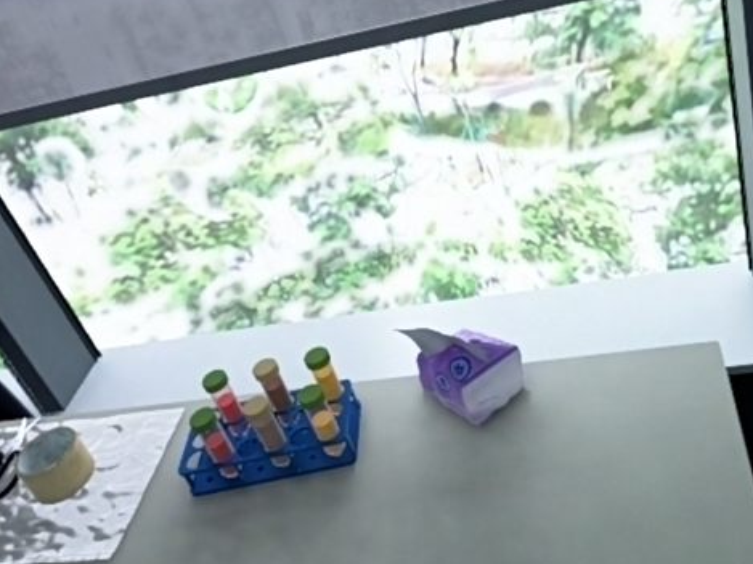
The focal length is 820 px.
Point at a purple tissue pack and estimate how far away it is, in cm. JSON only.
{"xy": [477, 371], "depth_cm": 102.8}
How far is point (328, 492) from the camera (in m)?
1.014
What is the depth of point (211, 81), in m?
1.235
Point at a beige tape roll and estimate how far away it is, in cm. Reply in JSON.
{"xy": [48, 476], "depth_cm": 110.2}
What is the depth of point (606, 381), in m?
1.040
